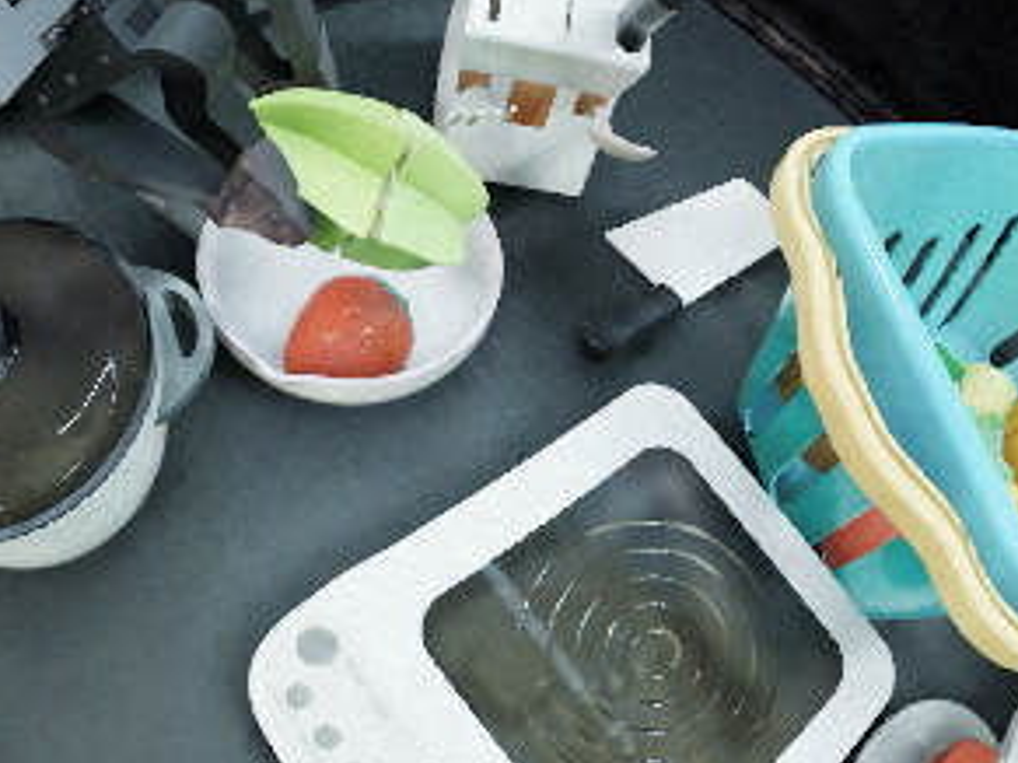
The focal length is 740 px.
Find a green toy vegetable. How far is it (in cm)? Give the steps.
Location: (362, 131)
Edge pixels: (297, 175), (402, 128)
Size in the image = √((402 - 297)² + (175 - 128)²) = 115 px
Actual size ≈ 3.1 cm
Depth = focal length × actual size / size in the image = 740 × 3.1 / 115 = 19.9 cm
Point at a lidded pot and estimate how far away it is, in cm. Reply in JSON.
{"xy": [22, 421], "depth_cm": 18.2}
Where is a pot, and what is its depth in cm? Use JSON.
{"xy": [71, 540], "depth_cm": 20.0}
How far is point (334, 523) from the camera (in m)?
0.249
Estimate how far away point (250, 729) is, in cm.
20.3
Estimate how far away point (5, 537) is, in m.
0.169
